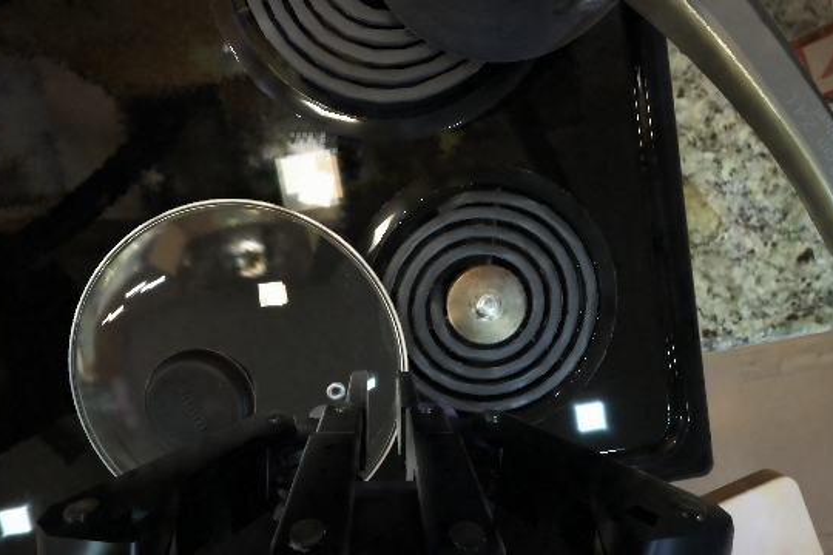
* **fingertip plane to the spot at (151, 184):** 114 mm
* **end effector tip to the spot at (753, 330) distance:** 359 mm
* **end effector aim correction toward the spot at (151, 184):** left 153 mm, up 99 mm
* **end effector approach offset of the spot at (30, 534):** 108 mm
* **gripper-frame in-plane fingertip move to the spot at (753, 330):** right 313 mm, down 14 mm
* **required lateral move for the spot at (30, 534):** left
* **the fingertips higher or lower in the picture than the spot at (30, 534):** higher
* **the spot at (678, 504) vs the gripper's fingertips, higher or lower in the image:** lower
